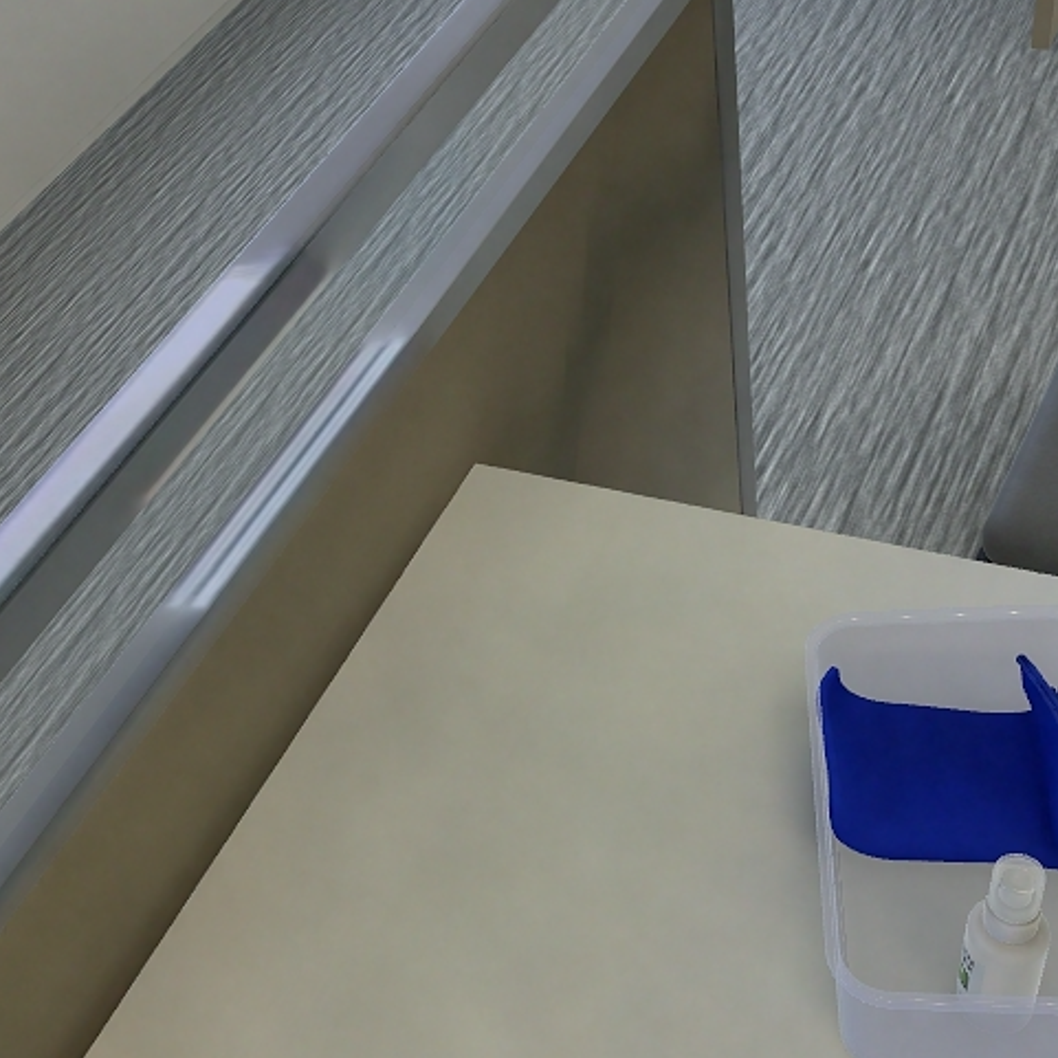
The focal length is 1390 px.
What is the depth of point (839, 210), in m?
2.375
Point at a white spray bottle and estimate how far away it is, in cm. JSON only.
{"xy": [986, 942], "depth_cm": 65.2}
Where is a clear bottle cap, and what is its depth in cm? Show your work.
Pixel: (1021, 889)
Endpoints: (1011, 923), (1022, 853)
Span in the image = sqrt((1022 - 1011)**2 + (923 - 853)**2) = 71 px
Actual span ~ 3.3 cm
Distance = focal length * actual span / span in the image = 1390 * 3.3 / 71 = 64.6 cm
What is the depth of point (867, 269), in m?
2.255
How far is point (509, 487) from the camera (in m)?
1.058
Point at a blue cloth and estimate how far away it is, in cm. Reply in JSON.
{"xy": [911, 753], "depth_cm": 78.4}
